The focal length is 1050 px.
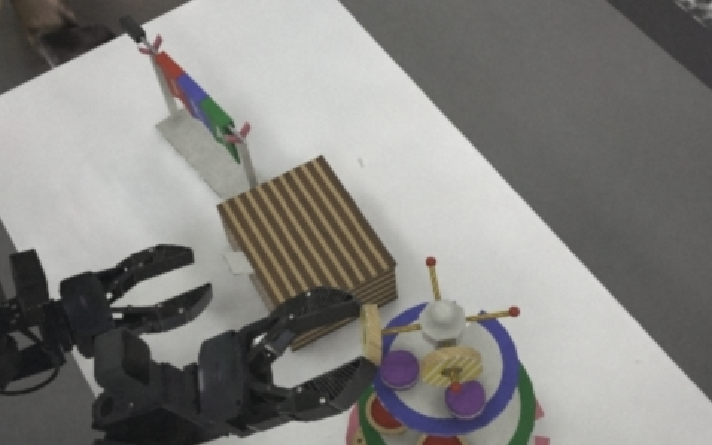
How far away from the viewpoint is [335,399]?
2.931 ft

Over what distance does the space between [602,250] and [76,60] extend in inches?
45.95

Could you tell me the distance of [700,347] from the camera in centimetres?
207.4

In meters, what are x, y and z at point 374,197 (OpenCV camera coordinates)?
(0.025, -0.034, 1.420)

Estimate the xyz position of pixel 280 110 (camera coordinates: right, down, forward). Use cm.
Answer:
(-10.9, -16.2, 152.1)

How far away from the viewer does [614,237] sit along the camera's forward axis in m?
2.232

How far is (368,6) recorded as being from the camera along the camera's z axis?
2.679 m

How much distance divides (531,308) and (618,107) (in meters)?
1.246

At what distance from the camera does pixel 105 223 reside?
143.4 centimetres

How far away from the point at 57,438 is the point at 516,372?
135.5 centimetres

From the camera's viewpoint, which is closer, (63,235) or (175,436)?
(175,436)

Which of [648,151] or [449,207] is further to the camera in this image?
[648,151]

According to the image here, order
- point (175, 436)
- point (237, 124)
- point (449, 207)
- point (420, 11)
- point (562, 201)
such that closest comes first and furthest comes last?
point (175, 436)
point (449, 207)
point (237, 124)
point (562, 201)
point (420, 11)

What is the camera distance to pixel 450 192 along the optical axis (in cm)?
141.3

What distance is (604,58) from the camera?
8.248 ft

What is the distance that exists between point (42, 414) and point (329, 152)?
1.002 metres

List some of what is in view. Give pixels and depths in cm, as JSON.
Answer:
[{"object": "stand", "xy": [437, 329], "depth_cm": 91.6}, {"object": "ring", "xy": [368, 341], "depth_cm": 90.4}, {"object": "metal rod", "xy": [133, 29], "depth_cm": 141.6}, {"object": "macaron", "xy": [405, 372], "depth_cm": 97.3}, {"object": "striped box", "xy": [286, 241], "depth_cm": 129.3}]

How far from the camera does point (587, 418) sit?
121.6 centimetres
